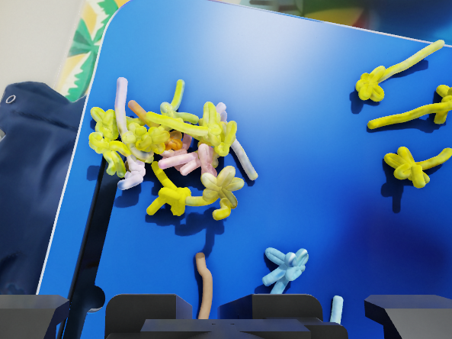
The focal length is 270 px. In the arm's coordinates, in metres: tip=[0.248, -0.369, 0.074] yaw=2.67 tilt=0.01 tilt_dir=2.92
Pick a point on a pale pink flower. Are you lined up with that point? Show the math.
Pale pink flower: pixel (192, 156)
Spot straight below the gripper: (200, 292)
Error right in the image ≈ -0.005 m
Error up in the image ≈ 0.116 m
Image right, in the arm's axes = (cos(yaw), sin(yaw)) = (cos(2.67), sin(2.67)) = (-0.891, 0.454)
Image up, in the arm's axes = (-sin(yaw), cos(yaw)) = (-0.454, -0.891)
Move = error right × image right + error up × image up = -0.005 × (-0.891, 0.454) + 0.116 × (-0.454, -0.891) = (-0.048, -0.106) m
Goal = tip + move = (0.248, -0.369) + (-0.048, -0.106) = (0.200, -0.475) m
Distance to move = √((-0.048)² + (-0.106)²) = 0.116 m
Lined up (within 0.02 m)? 0.116 ≥ 0.02, so no
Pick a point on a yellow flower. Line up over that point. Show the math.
Yellow flower: pixel (212, 137)
Spot straight below the gripper: (200, 292)
Error right in the image ≈ 0.010 m
Error up in the image ≈ 0.128 m
Image right, in the arm's axes = (cos(yaw), sin(yaw)) = (cos(2.67), sin(2.67)) = (-0.891, 0.454)
Image up, in the arm's axes = (-sin(yaw), cos(yaw)) = (-0.454, -0.891)
Move = error right × image right + error up × image up = 0.010 × (-0.891, 0.454) + 0.128 × (-0.454, -0.891) = (-0.067, -0.110) m
Goal = tip + move = (0.248, -0.369) + (-0.067, -0.110) = (0.181, -0.479) m
Distance to move = √((-0.067)² + (-0.110)²) = 0.129 m
Lined up to begin with (within 0.02 m)? 0.129 ≥ 0.02, so no
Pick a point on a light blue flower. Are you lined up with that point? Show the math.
Light blue flower: pixel (290, 263)
Spot straight below the gripper: (200, 292)
Error right in the image ≈ 0.070 m
Error up in the image ≈ 0.027 m
Image right, in the arm's axes = (cos(yaw), sin(yaw)) = (cos(2.67), sin(2.67)) = (-0.891, 0.454)
Image up, in the arm's axes = (-sin(yaw), cos(yaw)) = (-0.454, -0.891)
Move = error right × image right + error up × image up = 0.070 × (-0.891, 0.454) + 0.027 × (-0.454, -0.891) = (-0.075, 0.008) m
Goal = tip + move = (0.248, -0.369) + (-0.075, 0.008) = (0.173, -0.361) m
Distance to move = √((-0.075)² + 0.008²) = 0.075 m
Lined up (within 0.02 m)? 0.075 ≥ 0.02, so no
